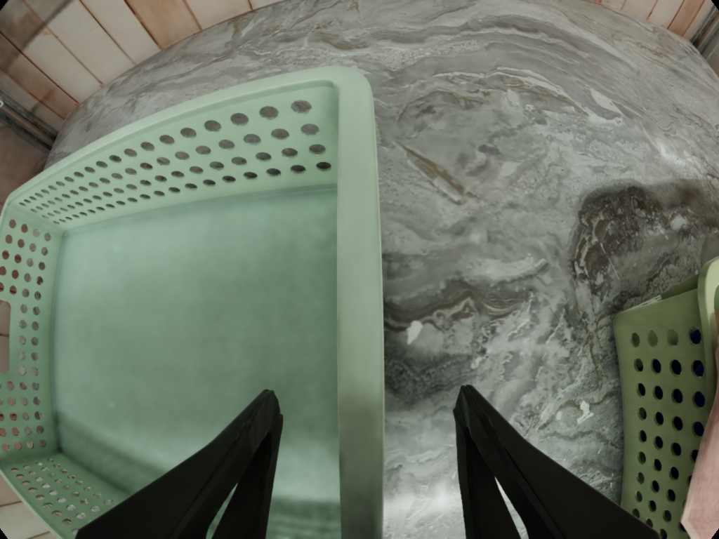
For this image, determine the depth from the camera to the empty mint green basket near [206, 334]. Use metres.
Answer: 0.168
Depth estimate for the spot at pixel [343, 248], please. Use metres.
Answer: 0.083
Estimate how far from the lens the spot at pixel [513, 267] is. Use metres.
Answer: 0.156
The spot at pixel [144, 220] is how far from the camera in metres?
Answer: 0.195
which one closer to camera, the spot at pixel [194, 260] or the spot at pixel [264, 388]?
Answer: spot at pixel [264, 388]
